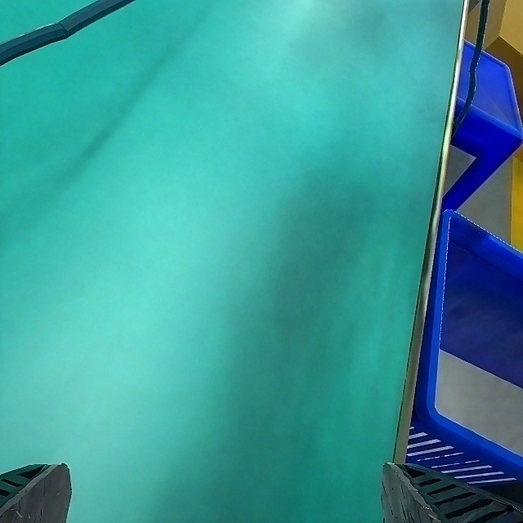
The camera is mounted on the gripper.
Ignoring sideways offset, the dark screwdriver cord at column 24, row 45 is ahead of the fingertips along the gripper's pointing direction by 8.0 centimetres.
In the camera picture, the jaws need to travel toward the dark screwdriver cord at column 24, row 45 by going up.
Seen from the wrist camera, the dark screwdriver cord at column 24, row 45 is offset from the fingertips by 6.8 centimetres left.
